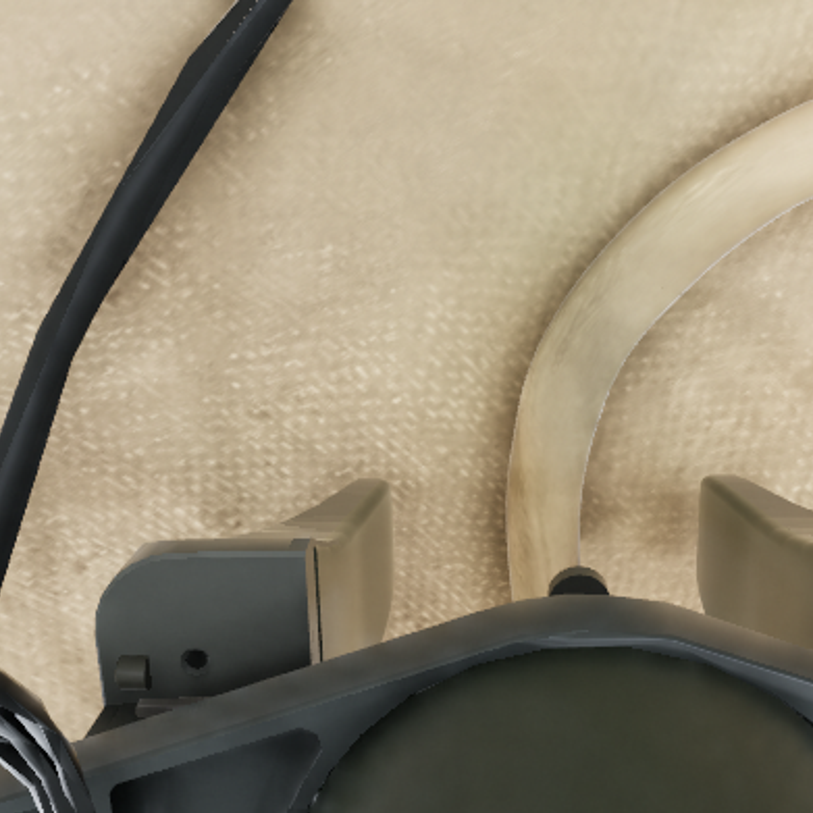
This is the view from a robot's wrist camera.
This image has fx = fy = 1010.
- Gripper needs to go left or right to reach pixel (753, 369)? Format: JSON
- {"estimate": "right"}
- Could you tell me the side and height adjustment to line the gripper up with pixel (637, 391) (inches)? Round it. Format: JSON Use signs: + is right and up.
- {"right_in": 1, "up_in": 1}
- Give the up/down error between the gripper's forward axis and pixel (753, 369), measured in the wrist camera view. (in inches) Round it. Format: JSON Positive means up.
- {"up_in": 1}
